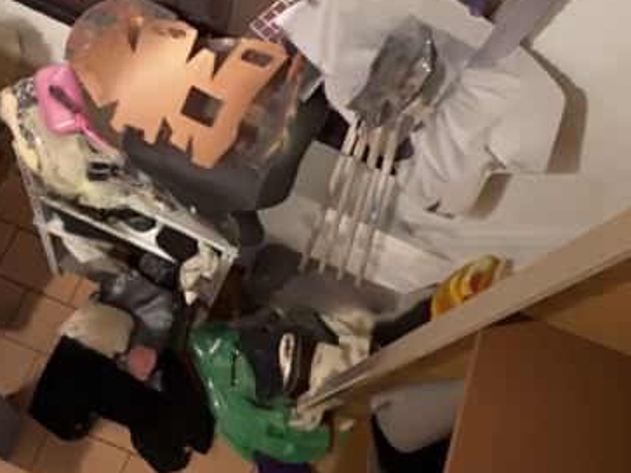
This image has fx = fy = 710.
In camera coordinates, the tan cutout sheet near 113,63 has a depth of 5.1 ft.
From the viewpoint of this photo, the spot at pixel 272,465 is 7.9 ft away.
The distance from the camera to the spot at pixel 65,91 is 5.0 ft.
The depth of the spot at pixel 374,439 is 7.3 ft.
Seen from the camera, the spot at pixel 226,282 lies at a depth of 8.7 ft.
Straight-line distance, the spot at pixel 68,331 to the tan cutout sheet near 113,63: 3.3 ft.
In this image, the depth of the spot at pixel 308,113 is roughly 5.4 ft.
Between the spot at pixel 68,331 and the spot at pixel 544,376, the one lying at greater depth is the spot at pixel 68,331.
